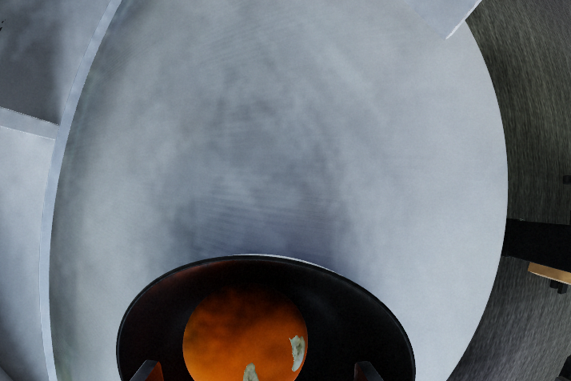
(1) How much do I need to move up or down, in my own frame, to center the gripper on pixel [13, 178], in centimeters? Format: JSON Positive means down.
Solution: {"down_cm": -9.4}
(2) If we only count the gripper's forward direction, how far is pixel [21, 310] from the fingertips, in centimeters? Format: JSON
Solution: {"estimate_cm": 1.3}
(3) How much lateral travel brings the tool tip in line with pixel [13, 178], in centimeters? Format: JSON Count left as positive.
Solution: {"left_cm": 16.5}
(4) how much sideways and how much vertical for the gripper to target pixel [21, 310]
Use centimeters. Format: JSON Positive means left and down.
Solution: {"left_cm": 17.0, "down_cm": 0.0}
